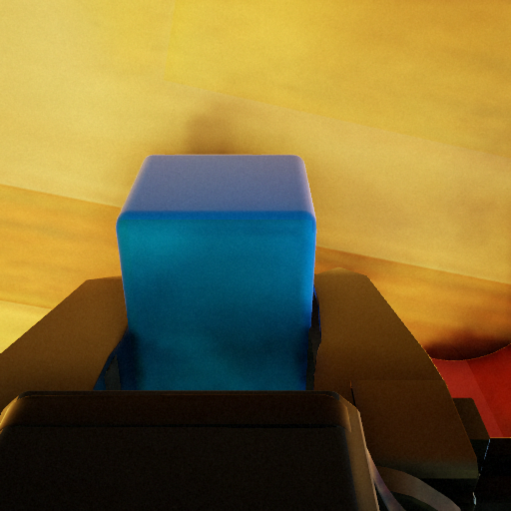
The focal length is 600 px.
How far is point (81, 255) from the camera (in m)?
0.135
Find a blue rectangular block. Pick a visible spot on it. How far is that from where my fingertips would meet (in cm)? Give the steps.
Where the fingertips would meet: at (226, 305), depth ≈ 11.8 cm
Blue rectangular block: at (200, 258), depth ≈ 8.6 cm
Forward = object depth - fingertip depth = 8.6 - 11.8 = -3.2 cm
Right of the fingertips ≈ -0.2 cm
Down from the fingertips ≈ -0.9 cm
Distance = sqrt(forward^2 + right^2 + down^2) = sqrt((-3.2)^2 + (-0.2)^2 + (-0.9)^2) = 3.3 cm
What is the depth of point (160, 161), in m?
0.103
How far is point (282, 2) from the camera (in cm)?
10.9
